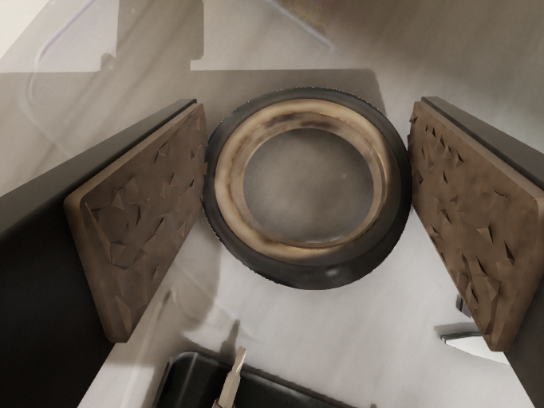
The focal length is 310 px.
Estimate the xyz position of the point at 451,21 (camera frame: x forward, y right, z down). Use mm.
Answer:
(101, 70, -70)

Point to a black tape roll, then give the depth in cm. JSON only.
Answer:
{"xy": [229, 208], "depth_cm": 7.8}

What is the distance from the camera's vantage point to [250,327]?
0.362ft

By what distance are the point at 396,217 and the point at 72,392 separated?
0.205 ft

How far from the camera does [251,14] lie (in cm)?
11.1

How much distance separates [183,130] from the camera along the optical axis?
2.53 inches

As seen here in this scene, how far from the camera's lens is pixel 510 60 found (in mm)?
98

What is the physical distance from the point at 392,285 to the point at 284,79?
80 millimetres

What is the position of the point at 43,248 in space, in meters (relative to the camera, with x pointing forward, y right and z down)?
(0.038, -0.024, 0.004)

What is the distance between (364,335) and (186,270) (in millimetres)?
61

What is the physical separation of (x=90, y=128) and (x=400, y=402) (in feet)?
0.453

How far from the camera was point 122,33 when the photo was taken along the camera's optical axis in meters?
0.119

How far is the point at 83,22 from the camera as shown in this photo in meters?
0.121

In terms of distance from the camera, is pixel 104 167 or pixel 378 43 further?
pixel 378 43

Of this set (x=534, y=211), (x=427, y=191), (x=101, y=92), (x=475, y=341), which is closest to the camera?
(x=534, y=211)

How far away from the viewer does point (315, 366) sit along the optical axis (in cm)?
10.7

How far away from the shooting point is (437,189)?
5.9 cm

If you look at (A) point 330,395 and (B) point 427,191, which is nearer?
(B) point 427,191
